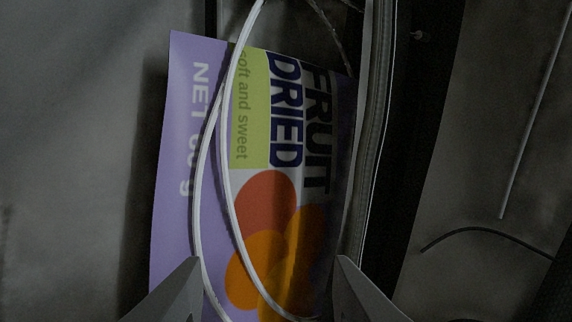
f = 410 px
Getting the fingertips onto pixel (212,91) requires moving 2 centimeters left, 3 centimeters up and 6 centimeters forward.
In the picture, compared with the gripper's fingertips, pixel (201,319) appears lower.
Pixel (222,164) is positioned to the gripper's left.
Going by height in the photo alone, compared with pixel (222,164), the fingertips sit lower.
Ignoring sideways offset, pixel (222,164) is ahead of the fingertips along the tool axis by 4 centimeters.
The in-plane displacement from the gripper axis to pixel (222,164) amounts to 2 centimeters left and 1 centimeter up.
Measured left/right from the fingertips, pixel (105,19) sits 6 centimeters left.
